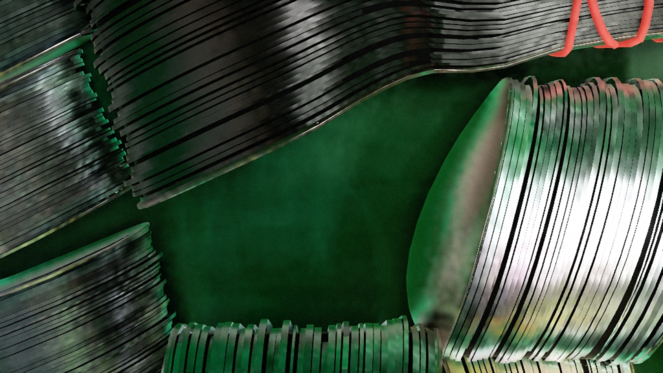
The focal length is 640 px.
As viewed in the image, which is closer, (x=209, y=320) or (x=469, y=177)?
(x=469, y=177)

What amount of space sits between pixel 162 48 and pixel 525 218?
7.2 cm

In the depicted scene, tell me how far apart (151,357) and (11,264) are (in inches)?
1.76

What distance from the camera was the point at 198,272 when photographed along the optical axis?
16.4cm

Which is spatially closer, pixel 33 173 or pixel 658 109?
pixel 658 109

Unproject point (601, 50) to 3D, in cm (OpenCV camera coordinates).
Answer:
(6.2, -3.1, 14.7)

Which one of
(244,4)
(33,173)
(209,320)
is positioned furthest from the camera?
(209,320)

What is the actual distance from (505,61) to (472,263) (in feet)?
0.143

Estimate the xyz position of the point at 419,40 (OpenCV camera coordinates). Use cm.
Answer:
(1.7, -2.8, 12.2)

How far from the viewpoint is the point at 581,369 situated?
142mm

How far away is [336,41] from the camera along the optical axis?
11.3cm

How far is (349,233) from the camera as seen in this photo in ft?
0.525

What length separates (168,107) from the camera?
117 millimetres

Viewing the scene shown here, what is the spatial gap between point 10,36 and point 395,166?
9.0cm

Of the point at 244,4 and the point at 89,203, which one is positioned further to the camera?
the point at 89,203

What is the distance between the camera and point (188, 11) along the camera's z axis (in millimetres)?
110

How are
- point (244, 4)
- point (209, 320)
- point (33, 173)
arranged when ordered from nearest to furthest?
point (244, 4) < point (33, 173) < point (209, 320)

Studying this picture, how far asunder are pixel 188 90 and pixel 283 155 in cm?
4.5

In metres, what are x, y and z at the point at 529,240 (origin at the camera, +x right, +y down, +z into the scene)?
(0.035, 0.010, 0.115)

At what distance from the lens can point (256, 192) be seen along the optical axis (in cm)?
15.8

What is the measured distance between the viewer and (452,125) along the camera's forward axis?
0.152 m

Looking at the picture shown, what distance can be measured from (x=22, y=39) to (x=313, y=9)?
0.223 ft

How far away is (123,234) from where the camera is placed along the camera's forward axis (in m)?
0.152
